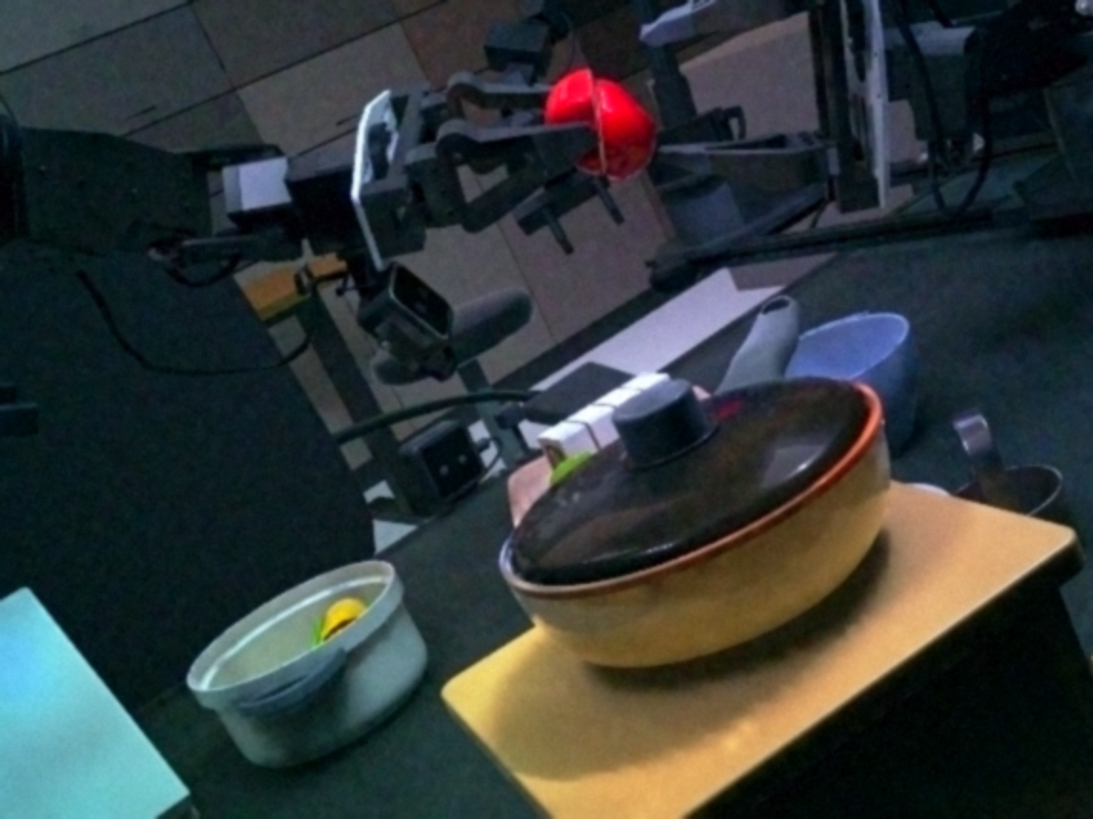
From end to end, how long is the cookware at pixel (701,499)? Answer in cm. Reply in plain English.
I'd say 11.8 cm.
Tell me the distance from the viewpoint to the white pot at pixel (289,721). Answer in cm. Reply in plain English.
I'd say 70.0 cm.
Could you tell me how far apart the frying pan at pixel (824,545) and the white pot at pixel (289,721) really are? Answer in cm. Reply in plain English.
About 42.6 cm.
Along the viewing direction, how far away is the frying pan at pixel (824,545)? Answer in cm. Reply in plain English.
It's 37.1 cm away.
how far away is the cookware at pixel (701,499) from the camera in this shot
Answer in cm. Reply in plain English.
37.0 cm from the camera.
